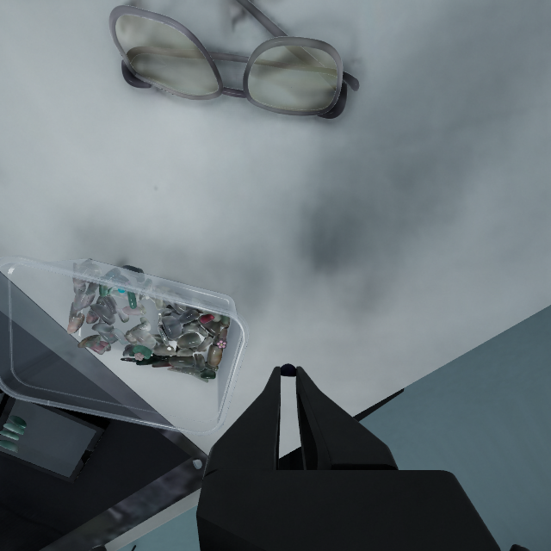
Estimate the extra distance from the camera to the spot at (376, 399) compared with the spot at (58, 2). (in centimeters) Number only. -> 9.4
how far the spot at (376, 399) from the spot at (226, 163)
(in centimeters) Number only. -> 26.1
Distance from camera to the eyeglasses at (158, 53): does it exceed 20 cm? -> no
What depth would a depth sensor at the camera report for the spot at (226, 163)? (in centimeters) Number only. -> 18.2
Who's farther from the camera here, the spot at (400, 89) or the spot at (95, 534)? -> spot at (95, 534)
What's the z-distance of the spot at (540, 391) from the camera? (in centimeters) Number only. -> 117.4
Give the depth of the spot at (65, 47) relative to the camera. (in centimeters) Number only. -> 16.1
